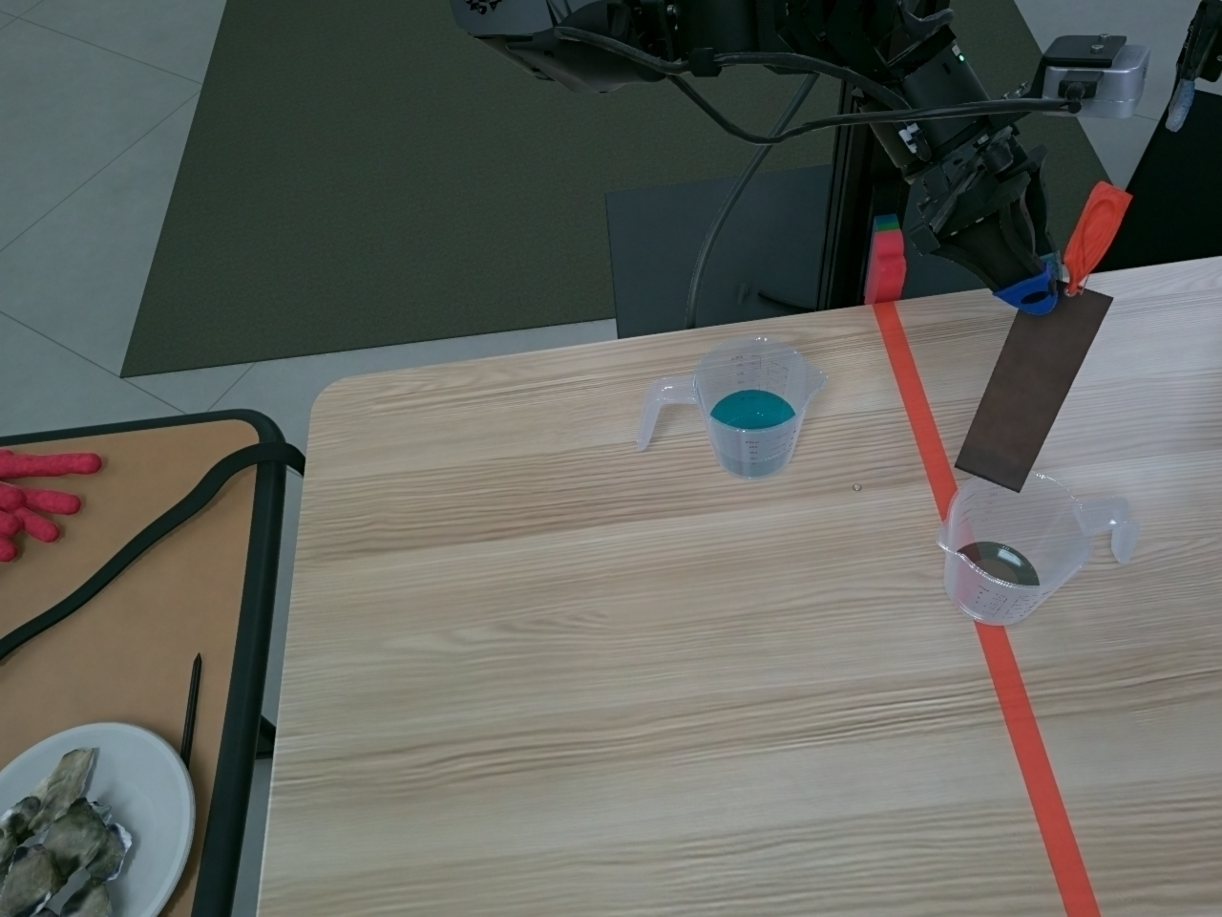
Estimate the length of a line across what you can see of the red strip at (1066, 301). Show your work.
Real span ~ 19.9 cm
Opposite edges: (981, 478), (1121, 190)
Apparent span = sqrt((1121 - 981)**2 + (478 - 190)**2) = 320 px
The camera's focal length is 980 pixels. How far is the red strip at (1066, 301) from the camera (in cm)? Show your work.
Distance = focal length * real span / apparent span = 980 * 19.9 / 320 = 60.9 cm
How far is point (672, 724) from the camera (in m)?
0.703
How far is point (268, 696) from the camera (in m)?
1.563
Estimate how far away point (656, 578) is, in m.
0.770
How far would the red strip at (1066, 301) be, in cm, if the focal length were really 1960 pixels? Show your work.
Distance = focal length * real span / apparent span = 1960 * 19.9 / 320 = 121.9 cm
